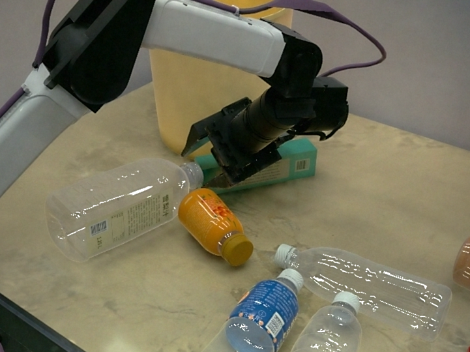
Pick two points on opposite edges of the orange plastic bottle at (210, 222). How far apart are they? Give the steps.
Real size ≈ 5.9 cm
Opposite edges: (194, 237), (227, 207)
Size in the image = √((227 - 194)² + (237 - 207)²) = 45 px
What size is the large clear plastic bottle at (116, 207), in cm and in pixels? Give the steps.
Real size ≈ 23.4 cm
Opposite edges: (49, 233), (202, 175)
Size in the image = √((202 - 49)² + (233 - 175)²) = 164 px
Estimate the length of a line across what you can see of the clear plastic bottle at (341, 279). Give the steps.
Real size ≈ 19.6 cm
Opposite edges: (285, 260), (446, 316)
Size in the image = √((446 - 285)² + (316 - 260)²) = 170 px
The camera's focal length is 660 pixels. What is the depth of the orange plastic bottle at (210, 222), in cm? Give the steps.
Distance from the camera = focal length · real size / size in the image = 660 · 5.9 / 45 = 86.5 cm
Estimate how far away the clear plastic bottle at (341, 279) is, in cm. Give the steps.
Distance from the camera = focal length · real size / size in the image = 660 · 19.6 / 170 = 76.1 cm
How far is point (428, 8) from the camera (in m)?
1.039
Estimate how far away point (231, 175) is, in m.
0.901
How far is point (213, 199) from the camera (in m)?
0.881
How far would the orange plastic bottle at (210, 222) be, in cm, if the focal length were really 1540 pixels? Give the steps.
Distance from the camera = focal length · real size / size in the image = 1540 · 5.9 / 45 = 201.9 cm
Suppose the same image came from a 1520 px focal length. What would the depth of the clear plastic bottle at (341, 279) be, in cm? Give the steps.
Distance from the camera = focal length · real size / size in the image = 1520 · 19.6 / 170 = 175.2 cm
